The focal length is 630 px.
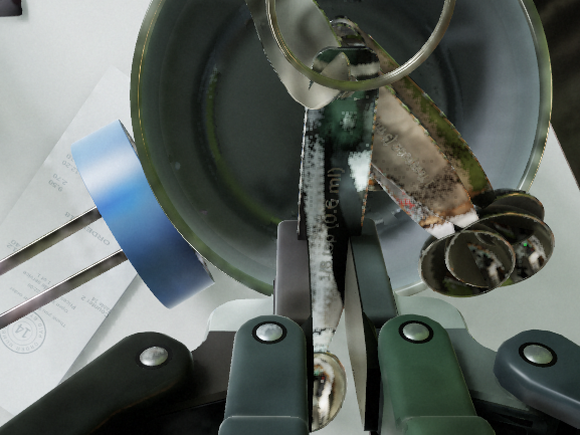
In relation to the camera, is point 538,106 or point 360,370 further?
point 538,106

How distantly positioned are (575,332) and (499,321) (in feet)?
0.153

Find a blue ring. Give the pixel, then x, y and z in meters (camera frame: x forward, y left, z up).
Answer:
[140,240], at (0.261, 0.063, -0.010)

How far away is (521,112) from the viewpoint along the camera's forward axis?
269 millimetres

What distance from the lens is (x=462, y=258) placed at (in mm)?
194

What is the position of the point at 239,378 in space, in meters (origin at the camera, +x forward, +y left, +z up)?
(0.094, 0.008, -0.024)

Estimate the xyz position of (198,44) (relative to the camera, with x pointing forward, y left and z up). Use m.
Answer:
(0.323, 0.047, 0.089)

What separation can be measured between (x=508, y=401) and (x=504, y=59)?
0.217m

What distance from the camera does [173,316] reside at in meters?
0.374

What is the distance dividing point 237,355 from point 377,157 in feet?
0.193

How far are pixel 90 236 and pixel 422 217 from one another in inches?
10.11

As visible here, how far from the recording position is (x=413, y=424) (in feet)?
0.268

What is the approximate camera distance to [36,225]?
36.6 centimetres

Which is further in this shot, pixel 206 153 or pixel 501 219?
pixel 206 153

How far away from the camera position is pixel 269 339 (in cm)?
10.1

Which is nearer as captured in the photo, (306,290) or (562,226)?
(306,290)

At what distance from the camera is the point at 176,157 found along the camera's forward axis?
29.1 centimetres

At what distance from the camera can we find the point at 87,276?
268mm

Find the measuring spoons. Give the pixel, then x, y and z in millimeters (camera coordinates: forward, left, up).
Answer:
(347,140), at (118, -11, 15)
